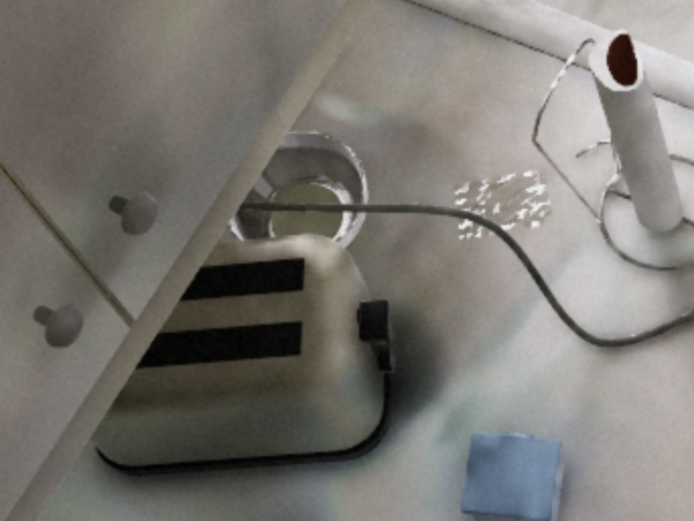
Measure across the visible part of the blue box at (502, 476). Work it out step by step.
True size ≈ 8.2 cm
Opposite edges: (465, 476), (562, 476)
Size in the image = 562 - 465 = 97 px
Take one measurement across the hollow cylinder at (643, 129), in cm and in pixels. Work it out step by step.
True size ≈ 4.3 cm
Opposite edges: (612, 140), (661, 124)
Size in the image = √((661 - 612)² + (140 - 124)²) = 52 px
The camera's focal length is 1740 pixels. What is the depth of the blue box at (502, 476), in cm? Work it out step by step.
Distance = focal length × true size / size in the image = 1740 × 8.2 / 97 = 147.1 cm
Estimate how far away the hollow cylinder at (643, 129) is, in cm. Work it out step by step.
Distance = focal length × true size / size in the image = 1740 × 4.3 / 52 = 143.9 cm
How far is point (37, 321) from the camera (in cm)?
99.4
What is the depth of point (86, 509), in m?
1.575
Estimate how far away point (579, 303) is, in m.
1.604
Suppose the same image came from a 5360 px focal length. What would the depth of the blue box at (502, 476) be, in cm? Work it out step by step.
Distance = focal length × true size / size in the image = 5360 × 8.2 / 97 = 453.1 cm
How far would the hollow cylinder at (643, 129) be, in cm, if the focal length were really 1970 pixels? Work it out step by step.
Distance = focal length × true size / size in the image = 1970 × 4.3 / 52 = 162.9 cm
